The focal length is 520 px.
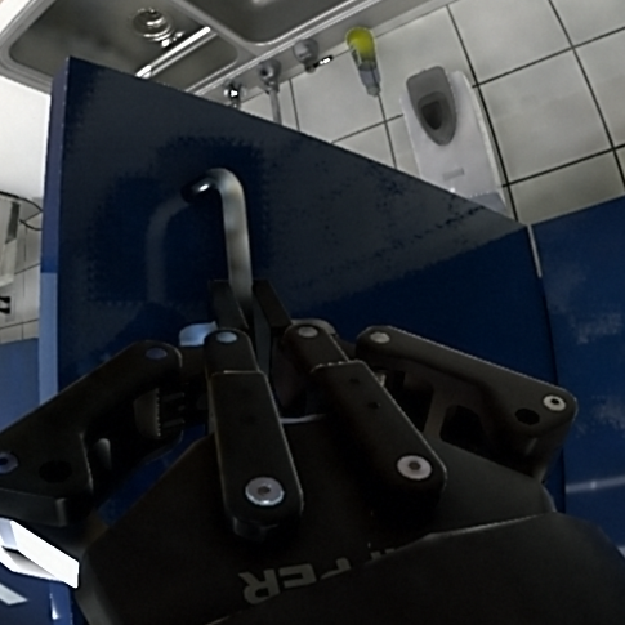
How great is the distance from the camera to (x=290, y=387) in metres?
0.137

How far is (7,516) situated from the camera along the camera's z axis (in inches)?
2.97

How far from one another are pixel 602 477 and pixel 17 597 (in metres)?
1.133

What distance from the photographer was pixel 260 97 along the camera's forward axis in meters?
1.160

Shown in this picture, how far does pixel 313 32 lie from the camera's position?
0.959 metres

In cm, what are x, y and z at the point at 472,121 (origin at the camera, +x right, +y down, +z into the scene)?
(27.8, -30.2, 80.7)

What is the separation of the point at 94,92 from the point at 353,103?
94.6cm

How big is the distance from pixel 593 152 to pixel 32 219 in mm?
1776

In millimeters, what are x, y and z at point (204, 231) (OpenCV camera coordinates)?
(-41, -31, 193)

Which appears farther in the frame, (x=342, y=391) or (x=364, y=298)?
(x=364, y=298)

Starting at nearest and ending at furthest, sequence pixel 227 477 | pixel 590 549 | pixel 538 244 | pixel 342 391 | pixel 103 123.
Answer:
pixel 590 549
pixel 227 477
pixel 342 391
pixel 103 123
pixel 538 244

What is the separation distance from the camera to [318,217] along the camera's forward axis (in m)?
0.246

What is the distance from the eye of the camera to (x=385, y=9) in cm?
91.1

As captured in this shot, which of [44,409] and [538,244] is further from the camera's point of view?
[538,244]

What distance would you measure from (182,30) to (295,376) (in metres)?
1.166

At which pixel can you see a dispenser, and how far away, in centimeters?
[425, 94], 82.7 centimeters

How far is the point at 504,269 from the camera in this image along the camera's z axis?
0.414m

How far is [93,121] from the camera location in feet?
0.537
